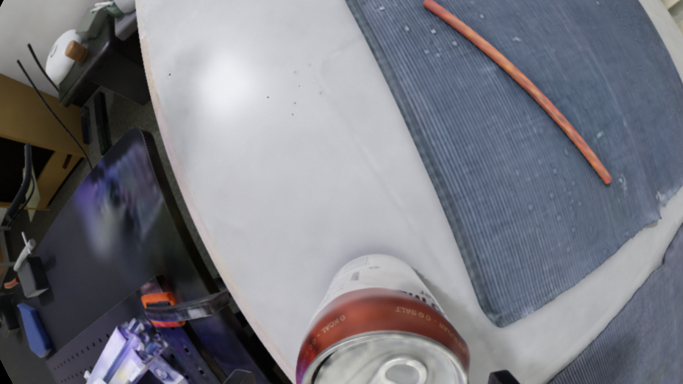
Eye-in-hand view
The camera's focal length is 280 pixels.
Query: From the wrist camera view, how far is the placemat at pixel column 645, row 345 from the fingertips (cm)? Leave out the unit.
Result: 35.3
Query: How much up or down, in end-effector terms, separates the jaws' aim from the thin orange-brown rod (cm)?
Result: 20.2 up
Query: In camera terms, does the TCP go up or down to point at the spot at pixel column 325, row 182?
Result: up
Query: The thin orange-brown rod — depth (cm)? Leave out the unit.
Result: 19.8
Query: left shift needed to align gripper with the thin orange-brown rod? Answer yes or no.
Result: No.
Query: How far away from the fingertips is the spot at pixel column 167, row 319 (cm)? Leave out the unit.
Result: 18.8
